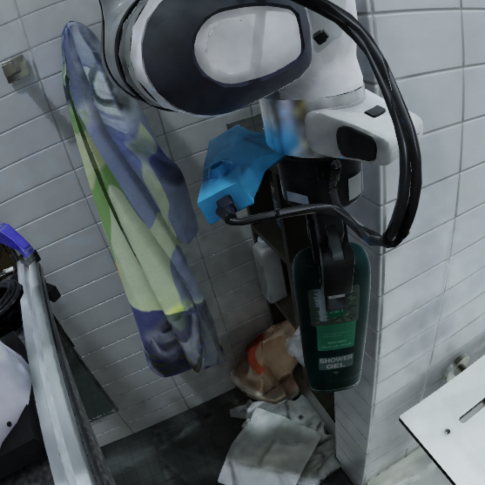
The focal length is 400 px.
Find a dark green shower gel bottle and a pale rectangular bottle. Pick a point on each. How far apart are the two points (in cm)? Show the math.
Dark green shower gel bottle: at (333, 364), depth ≈ 48.0 cm
Pale rectangular bottle: at (265, 265), depth ≈ 109.1 cm
Offset across the image ≈ 13.8 cm
Depth offset = 109.1 - 48.0 = 61.1 cm
Distance = sqrt(offset across the image^2 + depth offset^2) = sqrt(13.8^2 + 61.1^2) = 62.6 cm
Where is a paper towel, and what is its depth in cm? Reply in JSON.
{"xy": [260, 453], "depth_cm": 115.6}
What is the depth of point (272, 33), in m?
0.209
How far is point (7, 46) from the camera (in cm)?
63.9
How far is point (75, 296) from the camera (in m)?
1.002
